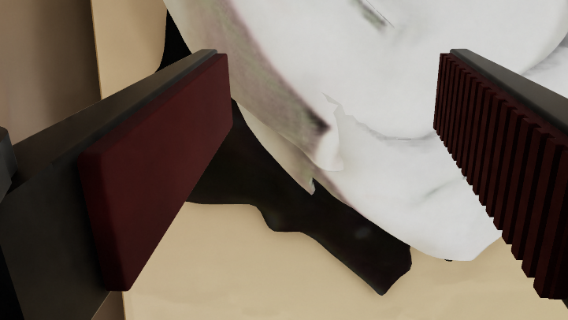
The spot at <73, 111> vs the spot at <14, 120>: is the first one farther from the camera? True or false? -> true
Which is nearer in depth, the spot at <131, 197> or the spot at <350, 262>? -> the spot at <131, 197>
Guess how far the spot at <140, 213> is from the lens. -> ~2.6 inches
